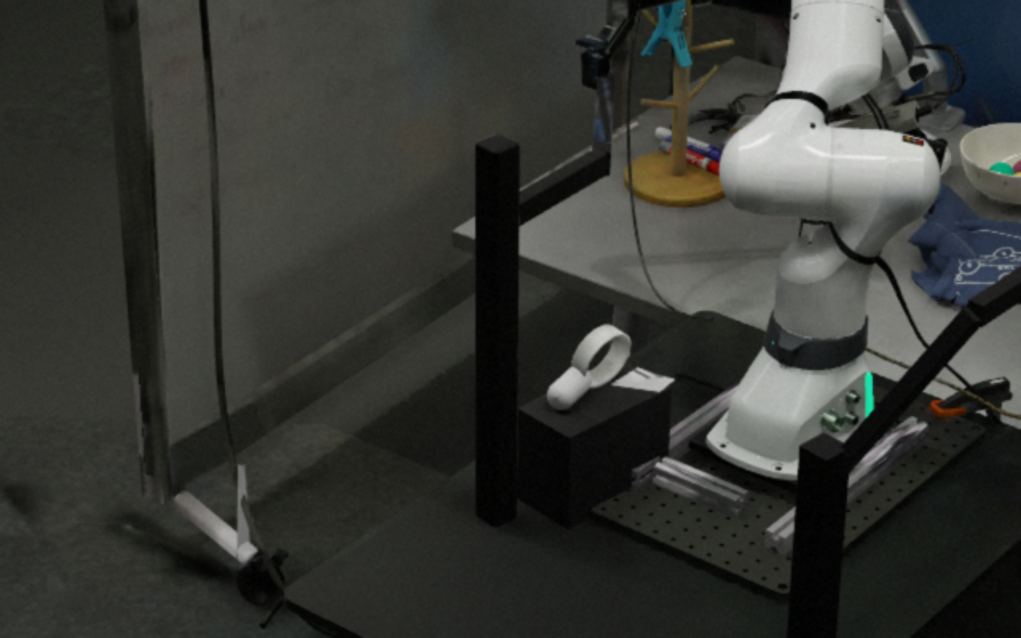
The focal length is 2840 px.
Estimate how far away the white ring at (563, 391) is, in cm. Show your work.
Actual size ≈ 11.6 cm
Opposite edges: (563, 409), (618, 330)
Size in pixels = √((618 − 563)² + (409 − 330)²) = 96 px
Depth = focal length × actual size / size in pixels = 2840 × 11.6 / 96 = 343.2 cm
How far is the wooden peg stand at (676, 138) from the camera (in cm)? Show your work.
Actual size ≈ 20.4 cm
Opposite edges: (673, 68), (679, 207)
Size in pixels = √((679 − 673)² + (207 − 68)²) = 139 px
Depth = focal length × actual size / size in pixels = 2840 × 20.4 / 139 = 416.8 cm
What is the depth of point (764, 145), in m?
3.300
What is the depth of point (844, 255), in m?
3.330
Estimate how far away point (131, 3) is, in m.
4.192
